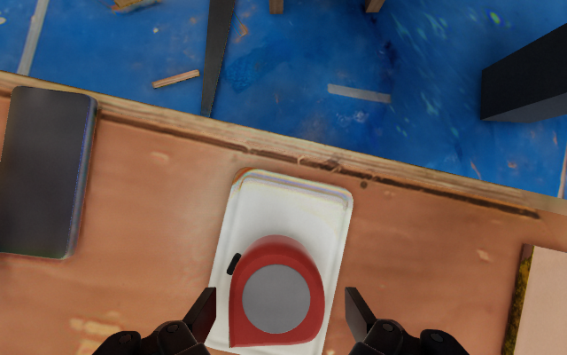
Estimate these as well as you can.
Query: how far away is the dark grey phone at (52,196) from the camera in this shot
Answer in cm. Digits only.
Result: 19.9
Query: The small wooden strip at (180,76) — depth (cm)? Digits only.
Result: 54.6
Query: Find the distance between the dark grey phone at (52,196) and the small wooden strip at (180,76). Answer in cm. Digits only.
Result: 44.4
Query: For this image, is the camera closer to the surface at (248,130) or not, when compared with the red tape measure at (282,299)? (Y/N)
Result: N
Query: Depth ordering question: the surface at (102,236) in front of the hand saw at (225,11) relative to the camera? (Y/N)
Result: Y
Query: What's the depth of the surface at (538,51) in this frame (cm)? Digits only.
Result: 43.4
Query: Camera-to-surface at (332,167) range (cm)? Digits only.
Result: 21.4
